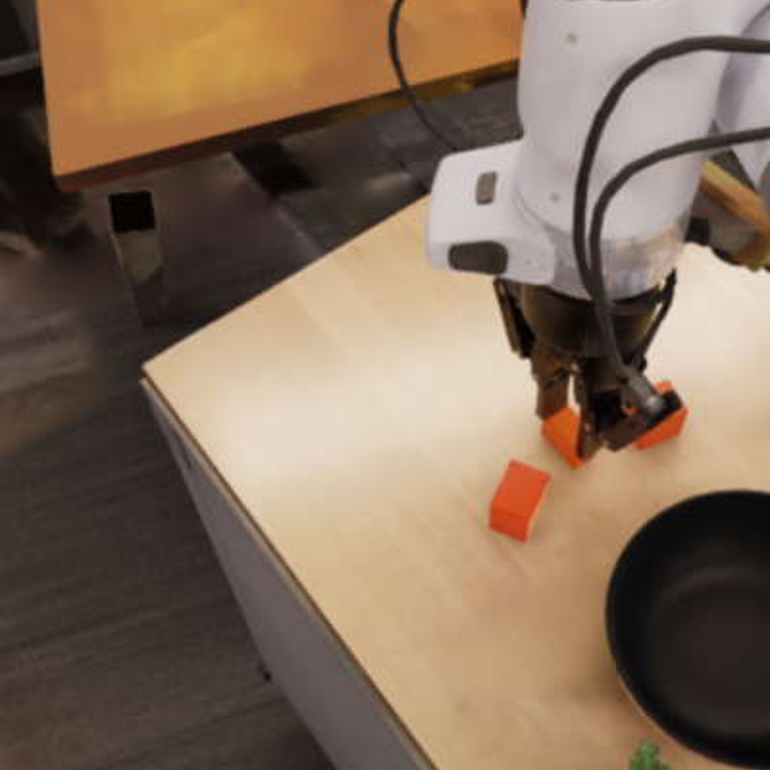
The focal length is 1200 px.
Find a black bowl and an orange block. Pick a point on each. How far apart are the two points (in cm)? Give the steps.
Black bowl: pixel (747, 680), depth ≈ 73.6 cm
Orange block: pixel (516, 484), depth ≈ 76.9 cm
Gap in the image plane ≈ 18.3 cm
Depth gap = 76.9 − 73.6 = 3.3 cm
Distance = √(gap in the image plane² + depth gap²) = √(18.3² + 3.3²) = 18.6 cm
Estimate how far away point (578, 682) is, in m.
0.745
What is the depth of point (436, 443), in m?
0.827
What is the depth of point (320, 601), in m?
0.779
